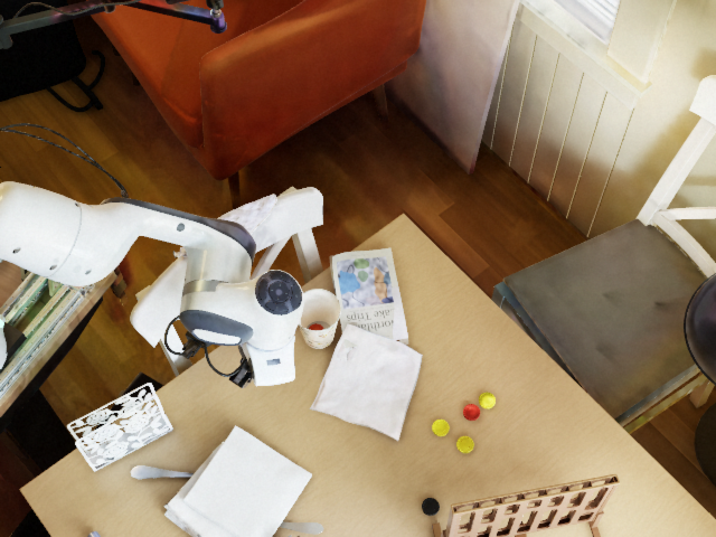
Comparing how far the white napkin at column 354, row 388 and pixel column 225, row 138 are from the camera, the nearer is the white napkin at column 354, row 388.
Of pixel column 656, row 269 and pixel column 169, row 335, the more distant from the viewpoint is pixel column 656, row 269.
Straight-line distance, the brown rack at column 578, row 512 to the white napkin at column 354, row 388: 1.5 ft.
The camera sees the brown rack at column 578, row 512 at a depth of 5.5 ft.
